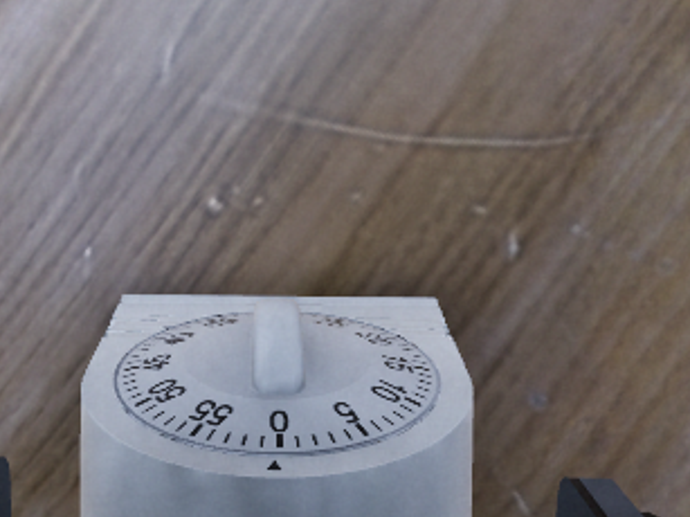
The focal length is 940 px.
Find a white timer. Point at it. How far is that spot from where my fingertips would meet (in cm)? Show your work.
Where the fingertips would meet: pixel (282, 508), depth ≈ 15.3 cm
White timer: pixel (194, 461), depth ≈ 15.6 cm
Ahead = object depth − fingertip depth = 15.6 − 15.3 = 0.3 cm
Right of the fingertips ≈ -1.5 cm
Down from the fingertips ≈ -0.7 cm
Total distance = √(ahead² + right² + down²) = √(0.3² + (-1.5)² + (-0.7)²) = 1.7 cm
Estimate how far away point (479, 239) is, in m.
0.23
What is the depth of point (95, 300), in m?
0.23
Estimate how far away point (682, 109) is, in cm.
22.5
